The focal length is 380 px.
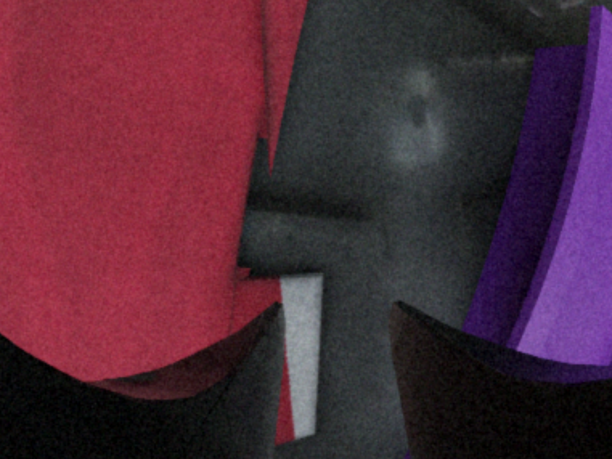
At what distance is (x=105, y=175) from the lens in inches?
5.91

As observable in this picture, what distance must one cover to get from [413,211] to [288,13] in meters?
0.12

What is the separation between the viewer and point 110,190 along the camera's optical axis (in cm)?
15.2

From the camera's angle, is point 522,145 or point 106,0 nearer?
point 106,0

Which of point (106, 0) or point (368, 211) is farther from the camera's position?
point (368, 211)

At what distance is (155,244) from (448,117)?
0.522 ft

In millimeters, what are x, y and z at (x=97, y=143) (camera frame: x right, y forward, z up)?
(-92, 145, 38)

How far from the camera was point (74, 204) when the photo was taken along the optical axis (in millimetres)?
150

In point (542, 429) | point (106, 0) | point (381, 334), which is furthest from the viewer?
point (381, 334)

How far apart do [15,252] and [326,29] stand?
0.18 metres

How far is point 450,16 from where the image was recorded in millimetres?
165

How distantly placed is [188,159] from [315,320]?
0.336 ft

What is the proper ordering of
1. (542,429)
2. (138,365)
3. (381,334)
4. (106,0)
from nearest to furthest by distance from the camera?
(542,429) → (106,0) → (138,365) → (381,334)

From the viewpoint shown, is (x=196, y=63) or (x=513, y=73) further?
(x=513, y=73)

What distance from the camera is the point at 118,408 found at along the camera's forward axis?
23 mm

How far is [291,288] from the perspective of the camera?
18.5cm

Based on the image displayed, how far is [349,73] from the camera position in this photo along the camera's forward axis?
6.50 inches

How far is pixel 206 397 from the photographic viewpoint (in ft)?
0.14

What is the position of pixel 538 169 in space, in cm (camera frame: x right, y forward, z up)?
(12.7, 17.7, 3.4)

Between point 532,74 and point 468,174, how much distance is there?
0.253ft

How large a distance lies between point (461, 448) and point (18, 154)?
0.20 m

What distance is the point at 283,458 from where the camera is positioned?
22.7 centimetres

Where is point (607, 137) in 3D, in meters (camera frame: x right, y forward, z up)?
(0.144, 0.136, 0.047)
